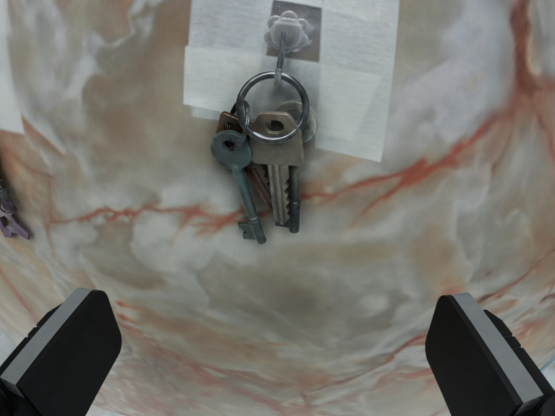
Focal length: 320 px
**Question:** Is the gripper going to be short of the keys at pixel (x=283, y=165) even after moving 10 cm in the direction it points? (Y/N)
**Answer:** N

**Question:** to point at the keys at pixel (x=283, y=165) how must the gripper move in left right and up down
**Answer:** Just 0.2 cm right and 2.1 cm up.

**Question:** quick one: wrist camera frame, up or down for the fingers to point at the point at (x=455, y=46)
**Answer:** Up, in the camera frame.

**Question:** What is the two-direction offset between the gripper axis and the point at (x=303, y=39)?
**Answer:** That's 1.1 cm right and 7.9 cm up.

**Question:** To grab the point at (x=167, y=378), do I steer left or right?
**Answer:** Left.

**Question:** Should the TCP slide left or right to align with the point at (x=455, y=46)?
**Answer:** Looks like right.

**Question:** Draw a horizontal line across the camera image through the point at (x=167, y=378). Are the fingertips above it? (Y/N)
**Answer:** Y.

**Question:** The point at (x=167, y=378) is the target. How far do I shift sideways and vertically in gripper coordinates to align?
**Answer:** The gripper should go 14.7 cm left and 26.8 cm down.

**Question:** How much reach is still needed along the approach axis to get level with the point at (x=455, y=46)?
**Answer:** Something like 7.7 cm.

